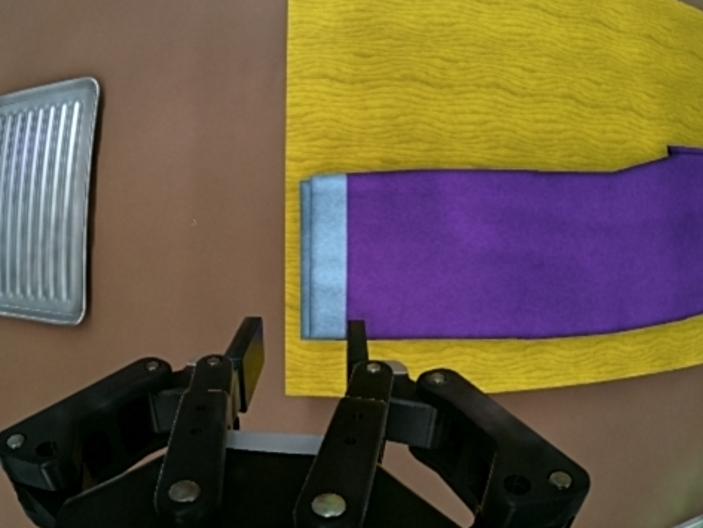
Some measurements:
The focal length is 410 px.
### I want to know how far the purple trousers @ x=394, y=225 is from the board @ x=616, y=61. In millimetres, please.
250

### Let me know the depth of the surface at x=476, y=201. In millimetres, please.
267

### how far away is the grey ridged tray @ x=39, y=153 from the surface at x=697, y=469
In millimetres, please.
897

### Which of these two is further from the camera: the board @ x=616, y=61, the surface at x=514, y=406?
surface at x=514, y=406

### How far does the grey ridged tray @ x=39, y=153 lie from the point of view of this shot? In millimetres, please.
339

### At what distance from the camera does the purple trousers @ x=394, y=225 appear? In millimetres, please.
267

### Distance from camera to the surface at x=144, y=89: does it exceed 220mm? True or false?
True

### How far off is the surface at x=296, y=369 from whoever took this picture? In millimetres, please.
278

